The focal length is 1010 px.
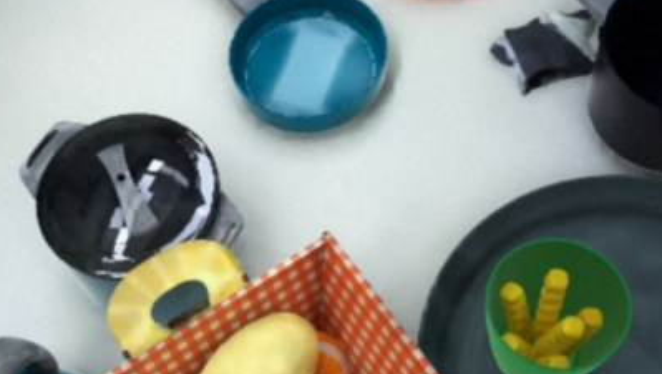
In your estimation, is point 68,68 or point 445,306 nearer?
point 445,306

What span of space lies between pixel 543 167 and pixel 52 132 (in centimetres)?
32.7

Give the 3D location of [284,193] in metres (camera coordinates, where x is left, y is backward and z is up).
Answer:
(0.032, -0.700, -0.005)

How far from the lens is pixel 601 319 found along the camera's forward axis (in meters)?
0.58

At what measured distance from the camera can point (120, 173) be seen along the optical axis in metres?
0.60

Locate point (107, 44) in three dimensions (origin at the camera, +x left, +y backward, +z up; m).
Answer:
(0.170, -0.768, 0.108)

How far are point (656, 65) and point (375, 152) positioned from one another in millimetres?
207

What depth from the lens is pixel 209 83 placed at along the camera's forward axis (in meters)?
0.75

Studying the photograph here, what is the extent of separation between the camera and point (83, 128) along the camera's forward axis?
63.0cm

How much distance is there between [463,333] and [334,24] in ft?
0.85

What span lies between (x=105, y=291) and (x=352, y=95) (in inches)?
9.27

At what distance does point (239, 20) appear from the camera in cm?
77.2

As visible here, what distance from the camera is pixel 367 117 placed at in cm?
72.6

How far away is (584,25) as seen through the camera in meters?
0.75

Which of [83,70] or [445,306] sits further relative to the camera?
[83,70]

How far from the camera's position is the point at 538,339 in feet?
2.04
